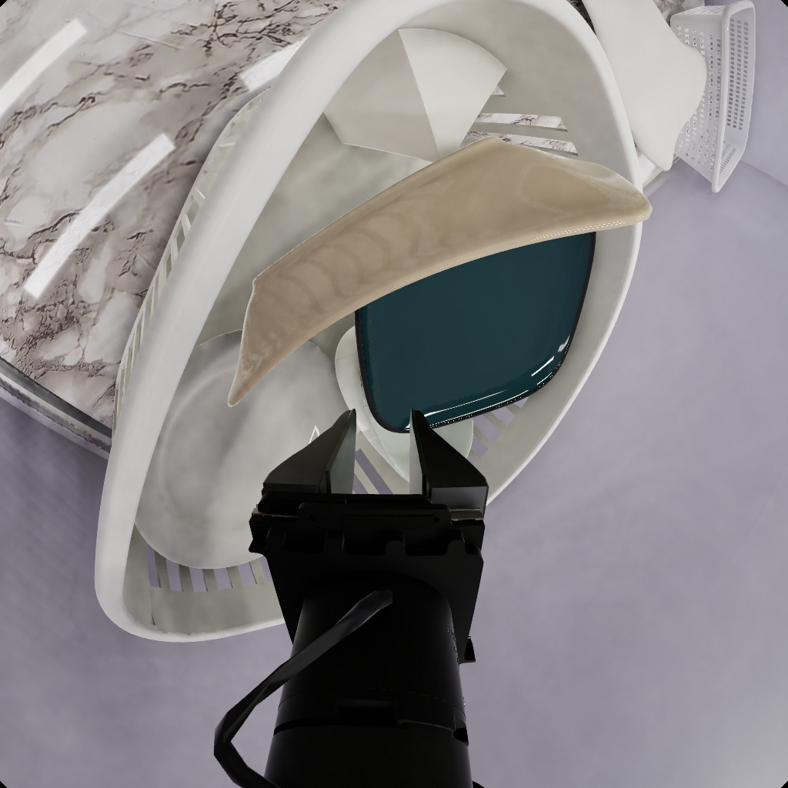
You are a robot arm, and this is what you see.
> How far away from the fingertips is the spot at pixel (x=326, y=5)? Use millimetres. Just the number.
276
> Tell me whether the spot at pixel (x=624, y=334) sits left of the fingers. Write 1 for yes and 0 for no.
0
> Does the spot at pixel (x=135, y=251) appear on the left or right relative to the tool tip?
left
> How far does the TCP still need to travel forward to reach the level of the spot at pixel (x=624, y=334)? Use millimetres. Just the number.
233
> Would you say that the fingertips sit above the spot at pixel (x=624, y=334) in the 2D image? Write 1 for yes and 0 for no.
0
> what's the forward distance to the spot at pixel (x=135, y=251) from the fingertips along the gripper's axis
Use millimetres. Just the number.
16
